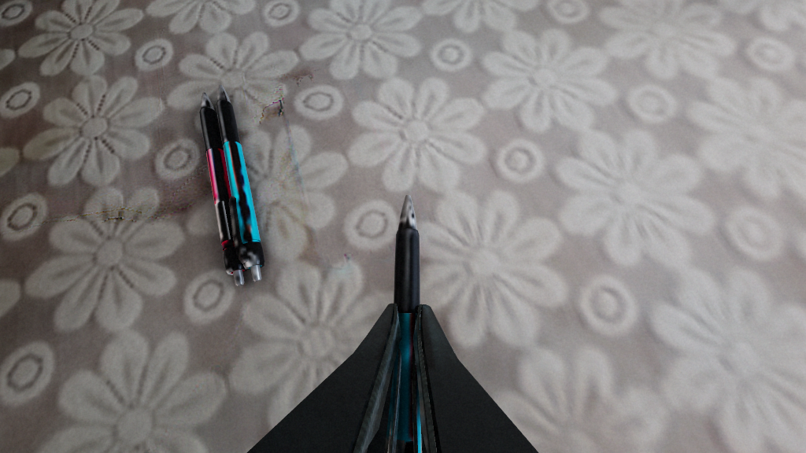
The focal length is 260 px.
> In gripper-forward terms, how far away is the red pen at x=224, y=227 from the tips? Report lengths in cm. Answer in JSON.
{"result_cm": 5.6}
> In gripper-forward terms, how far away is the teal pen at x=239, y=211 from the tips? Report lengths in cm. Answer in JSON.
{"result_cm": 6.3}
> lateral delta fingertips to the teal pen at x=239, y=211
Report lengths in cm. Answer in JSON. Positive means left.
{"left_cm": 9.9}
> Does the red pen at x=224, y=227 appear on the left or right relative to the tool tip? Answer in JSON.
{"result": "left"}
